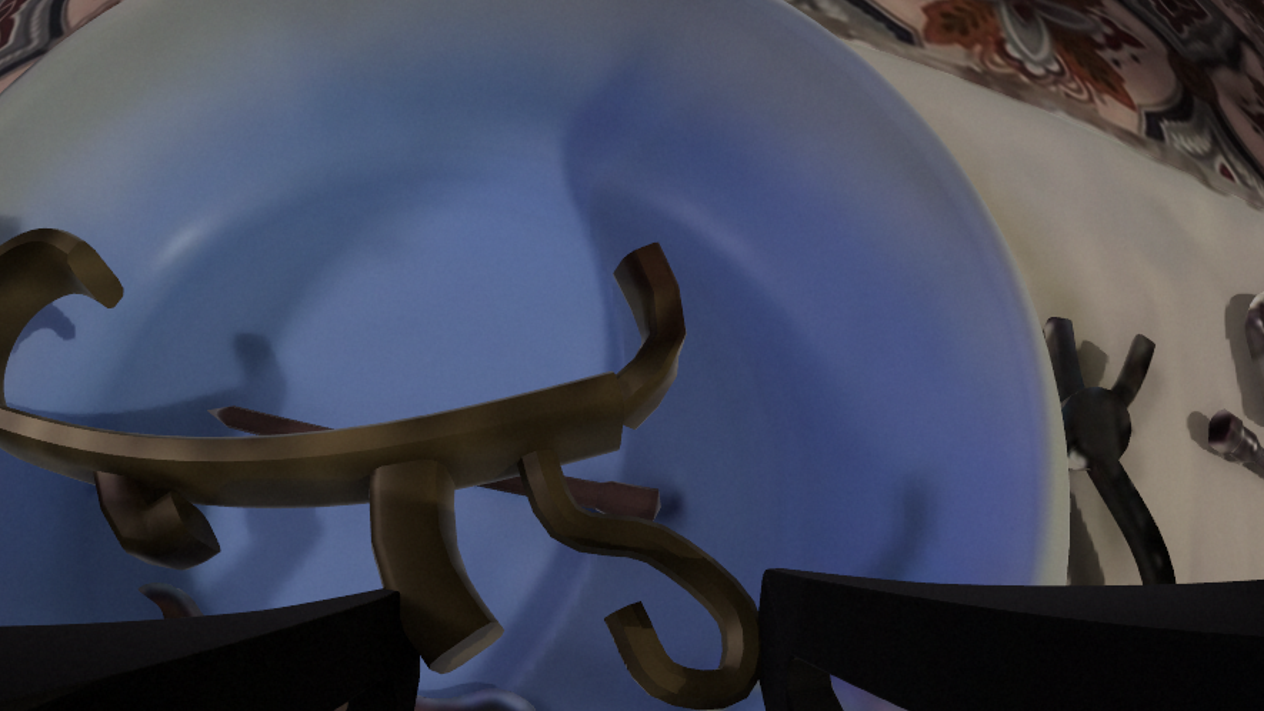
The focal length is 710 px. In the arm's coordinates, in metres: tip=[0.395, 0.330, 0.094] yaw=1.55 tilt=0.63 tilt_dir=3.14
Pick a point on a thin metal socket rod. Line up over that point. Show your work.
Thin metal socket rod: at (1244, 447)
Going straight down, the gripper lands at: (582, 665)
Error right in the picture ≈ 0.271 m
Error up in the picture ≈ 0.049 m
Picture right, in the arm's axes = (cos(yaw), sin(yaw)) = (cos(1.55), sin(1.55)) = (0.021, 1.000)
Picture up, in the arm's axes = (-sin(yaw), cos(yaw)) = (-1.000, 0.021)
Move = error right × picture right + error up × picture up = 0.271 × (0.021, 1.000) + 0.049 × (-1.000, 0.021) = (-0.043, 0.272) m
New position = tip + move = (0.395, 0.330) + (-0.043, 0.272) = (0.352, 0.602) m
Distance to move = √((-0.043)² + 0.272²) = 0.275 m
Lined up to begin with (within 0.02 m)? 0.275 ≥ 0.02, so no
